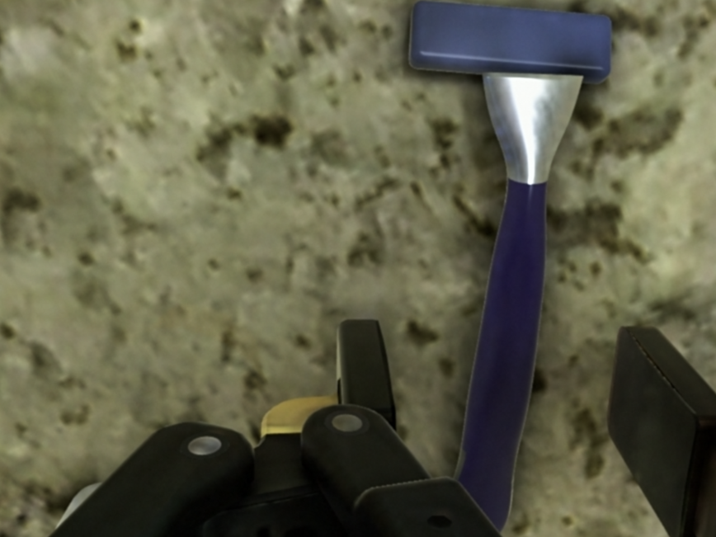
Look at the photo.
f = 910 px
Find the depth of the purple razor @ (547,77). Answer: 16.9 cm
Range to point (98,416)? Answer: 20.9 cm
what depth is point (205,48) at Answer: 18.3 cm
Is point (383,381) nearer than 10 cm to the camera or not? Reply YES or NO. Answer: NO
